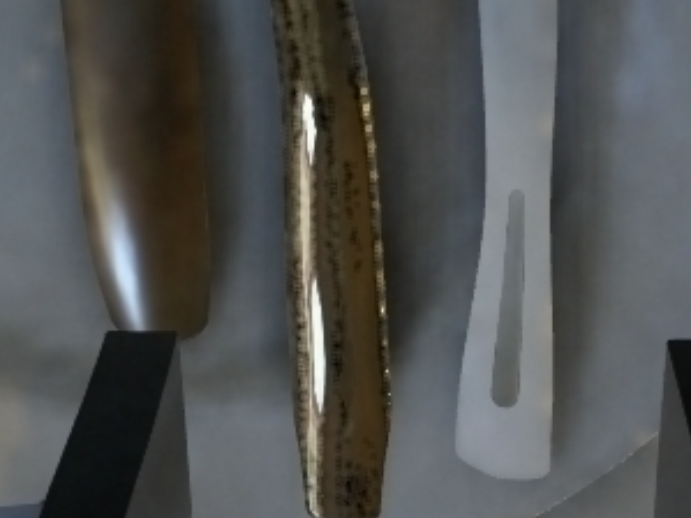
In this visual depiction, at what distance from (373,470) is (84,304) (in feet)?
0.168

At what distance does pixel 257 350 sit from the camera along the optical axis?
0.269 meters

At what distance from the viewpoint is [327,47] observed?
233mm

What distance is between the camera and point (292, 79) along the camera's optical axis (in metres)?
0.238

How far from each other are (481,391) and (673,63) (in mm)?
56

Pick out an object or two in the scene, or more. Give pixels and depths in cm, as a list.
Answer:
- metal fork (347, 200): 24.7 cm
- white plastic spoon (500, 366): 25.4 cm

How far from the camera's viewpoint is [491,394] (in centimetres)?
25.6

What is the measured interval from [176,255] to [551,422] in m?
0.061

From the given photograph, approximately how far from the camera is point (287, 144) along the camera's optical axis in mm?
246

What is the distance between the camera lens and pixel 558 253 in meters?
0.252

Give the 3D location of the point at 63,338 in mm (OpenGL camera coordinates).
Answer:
(-44, -12, -272)

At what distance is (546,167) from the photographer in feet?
0.785

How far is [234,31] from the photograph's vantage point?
0.820 ft

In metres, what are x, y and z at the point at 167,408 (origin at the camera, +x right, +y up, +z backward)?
(-0.016, -0.014, -0.161)
